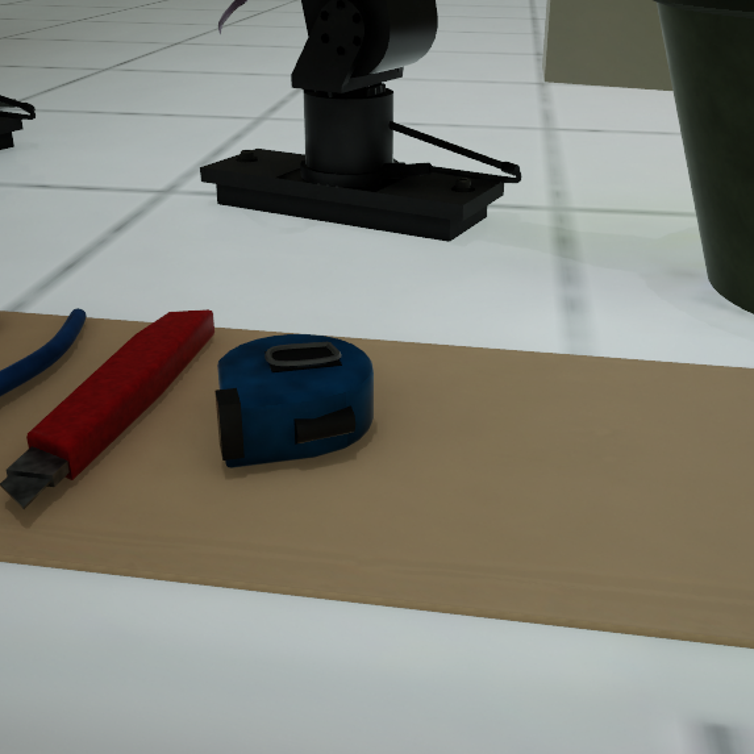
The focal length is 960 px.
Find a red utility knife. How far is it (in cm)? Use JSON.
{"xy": [59, 433], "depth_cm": 35.3}
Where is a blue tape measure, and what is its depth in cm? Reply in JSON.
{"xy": [287, 420], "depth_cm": 35.8}
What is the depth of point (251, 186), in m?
0.682
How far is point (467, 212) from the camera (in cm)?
62.5
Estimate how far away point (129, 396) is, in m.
0.386
